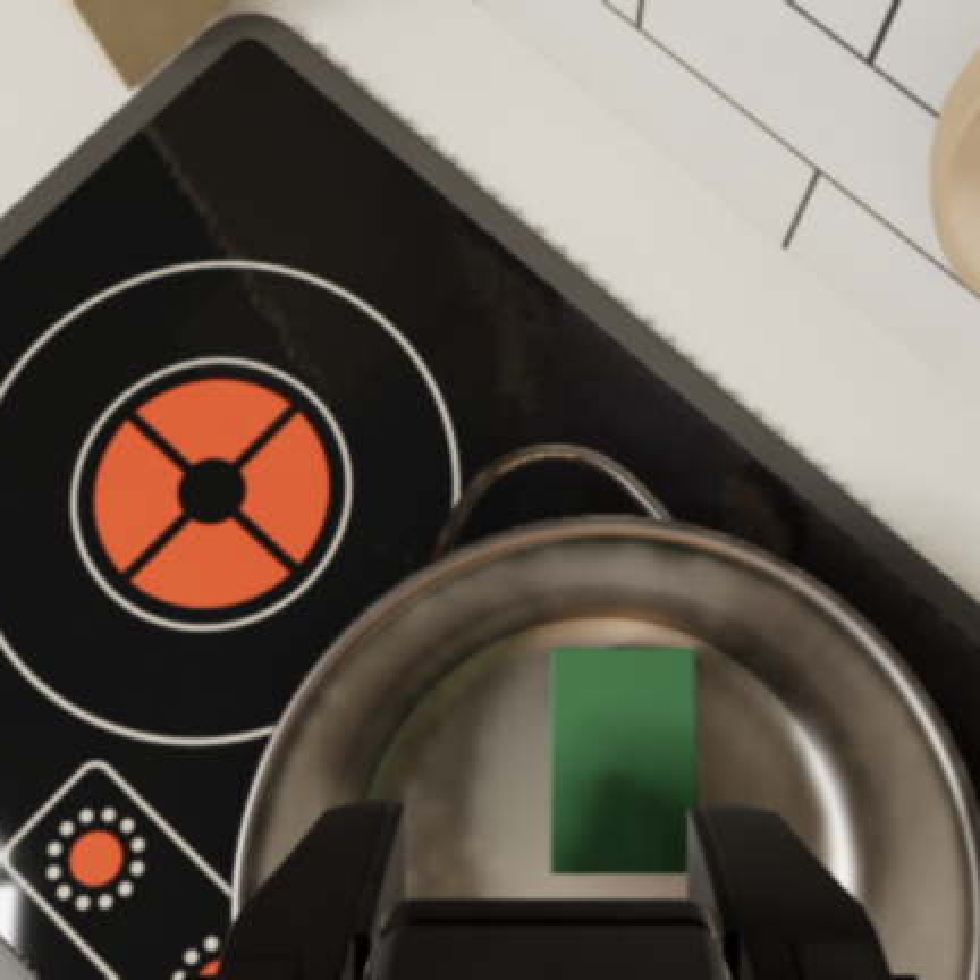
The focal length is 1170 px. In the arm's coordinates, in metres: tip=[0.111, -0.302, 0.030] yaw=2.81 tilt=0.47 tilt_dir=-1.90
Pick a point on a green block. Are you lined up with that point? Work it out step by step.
Green block: at (600, 724)
Where the gripper would land: (554, 870)
Gap right in the image ≈ 0.008 m
Gap up in the image ≈ 0.024 m
Image right, in the arm's axes = (cos(yaw), sin(yaw)) = (cos(2.81), sin(2.81)) = (-0.946, 0.326)
Image up, in the arm's axes = (-sin(yaw), cos(yaw)) = (-0.326, -0.946)
Move = gap right · image right + gap up · image up = 0.008 · (-0.946, 0.326) + 0.024 · (-0.326, -0.946) = (-0.015, -0.020) m
Target = tip + move = (0.111, -0.302) + (-0.015, -0.020) = (0.096, -0.322) m
Length of the move = √((-0.015)² + (-0.020)²) = 0.025 m
Lined up (within 0.02 m)? 0.025 ≥ 0.02, so no
